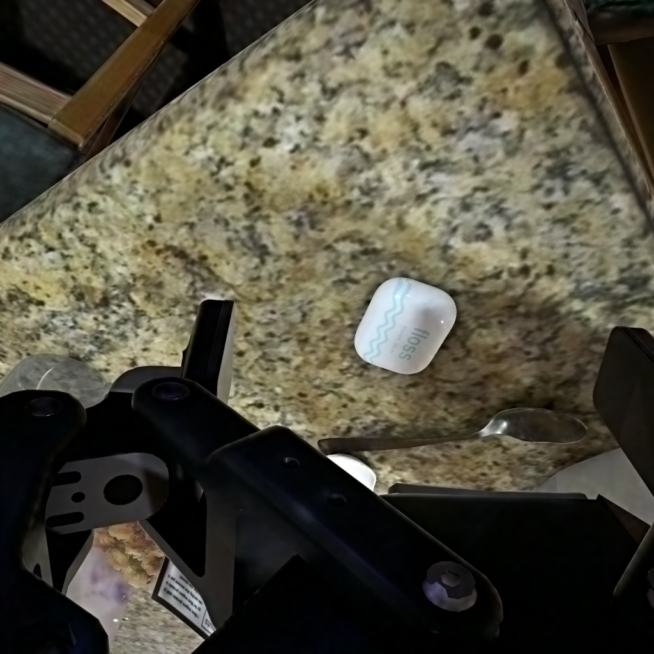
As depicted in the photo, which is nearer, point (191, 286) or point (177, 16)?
point (191, 286)

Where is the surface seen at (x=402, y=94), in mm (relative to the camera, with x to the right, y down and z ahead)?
(32, -100, 300)

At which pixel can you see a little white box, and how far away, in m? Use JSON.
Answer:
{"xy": [420, 324], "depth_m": 0.360}

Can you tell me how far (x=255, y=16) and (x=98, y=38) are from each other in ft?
1.03

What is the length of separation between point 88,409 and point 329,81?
225 millimetres

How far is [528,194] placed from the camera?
12.76 inches

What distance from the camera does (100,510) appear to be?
11.1 centimetres

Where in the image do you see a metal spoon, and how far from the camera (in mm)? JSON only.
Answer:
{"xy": [561, 426], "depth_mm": 417}

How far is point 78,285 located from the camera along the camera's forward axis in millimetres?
408

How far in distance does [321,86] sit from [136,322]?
19.4 centimetres

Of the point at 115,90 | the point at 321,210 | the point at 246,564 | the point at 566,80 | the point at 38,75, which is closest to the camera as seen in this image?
the point at 246,564

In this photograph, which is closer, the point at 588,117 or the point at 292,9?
the point at 588,117

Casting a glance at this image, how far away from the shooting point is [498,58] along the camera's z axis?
28.4 centimetres

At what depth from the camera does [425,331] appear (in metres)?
0.36

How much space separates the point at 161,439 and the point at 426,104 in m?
0.24

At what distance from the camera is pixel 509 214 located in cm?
33.3

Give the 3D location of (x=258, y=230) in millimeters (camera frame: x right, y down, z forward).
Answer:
(-35, -50, 362)

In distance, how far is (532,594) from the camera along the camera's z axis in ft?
0.27

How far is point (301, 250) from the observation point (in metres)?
0.37
